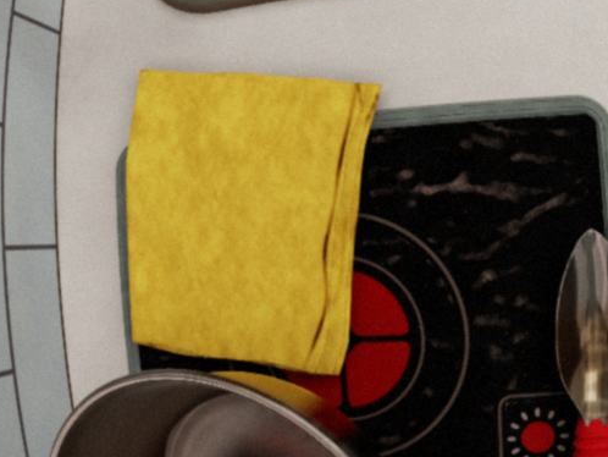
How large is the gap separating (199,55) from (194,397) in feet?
0.45

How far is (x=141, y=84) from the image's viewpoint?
248 mm

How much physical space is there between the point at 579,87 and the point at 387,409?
13.9 cm

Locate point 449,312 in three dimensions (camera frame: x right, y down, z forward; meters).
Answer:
(0.051, 0.030, 0.211)

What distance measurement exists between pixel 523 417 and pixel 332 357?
0.07 m

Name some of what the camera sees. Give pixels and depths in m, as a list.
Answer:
- spoon [597,329]: 0.192 m
- yellow cloth [263,254]: 0.225 m

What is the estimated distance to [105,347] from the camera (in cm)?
26.2

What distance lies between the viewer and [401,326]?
0.22 m

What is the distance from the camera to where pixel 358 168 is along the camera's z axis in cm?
21.7

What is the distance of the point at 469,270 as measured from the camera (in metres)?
0.21

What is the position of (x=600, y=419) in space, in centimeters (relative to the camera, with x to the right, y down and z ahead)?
(9.8, 6.6, 18.3)

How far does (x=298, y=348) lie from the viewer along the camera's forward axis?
22.1 centimetres

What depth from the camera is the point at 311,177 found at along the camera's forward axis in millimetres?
219

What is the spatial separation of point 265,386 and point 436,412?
0.08 m

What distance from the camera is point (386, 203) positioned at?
218mm
